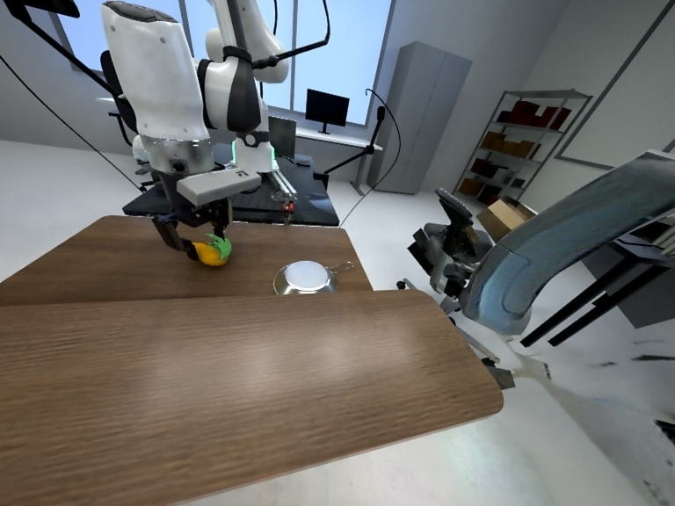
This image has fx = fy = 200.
**Is the silver pan @ 300,282 further away from the camera than the spot at 453,406?**
Yes.

**Find the distance between the yellow toy @ 212,256 and the camera. Give it in centimeters. Round it.**
40 cm.

**camera distance: the spot at 7,300 less than the spot at 73,485?**
No.

**what is distance of the spot at 119,366 to the camera
Give it in centimeters. Round it.**
15 cm.

**Please report the distance between the lens and the spot at 112,322. Give it in centimeters. Round it.**
18 cm.

**Can you tell how far the spot at 234,214 is from the camera (centimeters)? Round it.**
60 cm.

